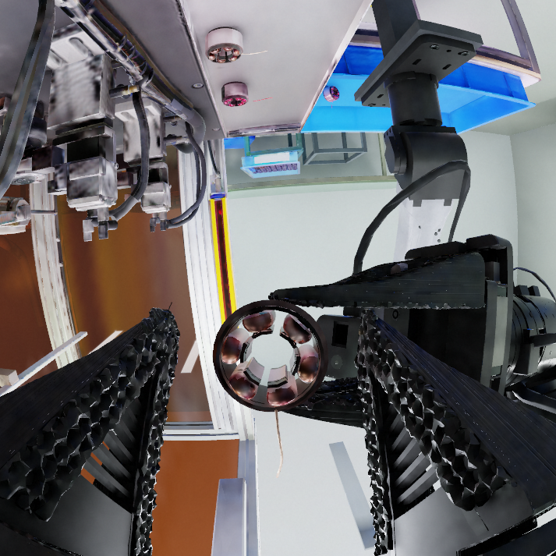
Is the gripper currently to the right of the hose at (x=21, y=126), so that it must move left?
Answer: Yes.
What is the forward (approach-axis) distance from the jaw tips to the hose at (x=21, y=126)?
Answer: Approximately 2.0 cm.
sideways offset the point at (x=355, y=296) vs gripper
Answer: Right: 3.0 cm.
Euclidean distance, fingertips → the point at (x=31, y=86)?
Answer: Approximately 12.0 cm.
